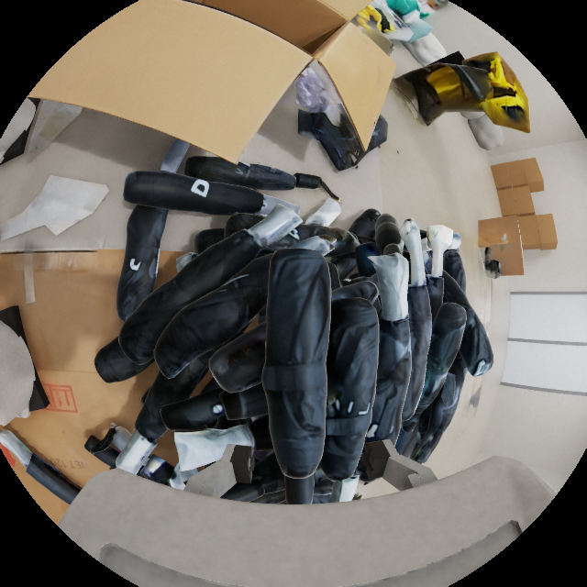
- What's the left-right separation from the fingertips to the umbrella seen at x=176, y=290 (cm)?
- Roughly 14 cm left for the umbrella seen at x=176, y=290.
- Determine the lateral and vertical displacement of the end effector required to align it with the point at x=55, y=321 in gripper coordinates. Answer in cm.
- The sideways and vertical offset from the gripper's axis to the point at x=55, y=321 is 38 cm left and 4 cm up.
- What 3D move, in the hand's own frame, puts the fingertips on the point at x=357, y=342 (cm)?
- In the tool frame, the offset from the fingertips to the point at x=357, y=342 is 5 cm right, 4 cm up and 10 cm forward.
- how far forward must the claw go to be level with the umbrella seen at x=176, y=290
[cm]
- 13 cm along the approach axis.
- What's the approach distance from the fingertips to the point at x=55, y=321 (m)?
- 0.11 m more.
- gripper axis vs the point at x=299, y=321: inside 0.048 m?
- No.
